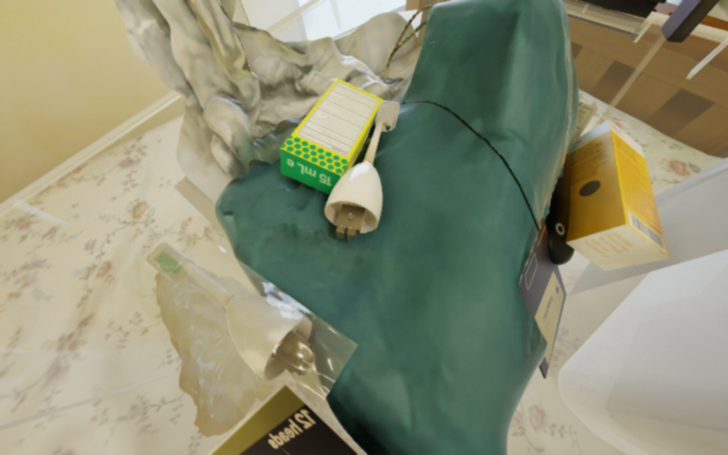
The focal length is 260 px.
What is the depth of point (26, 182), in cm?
70.9
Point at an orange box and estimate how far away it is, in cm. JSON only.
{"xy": [632, 221], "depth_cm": 18.7}
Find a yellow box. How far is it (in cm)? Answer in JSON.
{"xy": [345, 131], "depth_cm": 19.7}
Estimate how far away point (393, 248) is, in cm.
17.1
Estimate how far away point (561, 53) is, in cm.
17.1
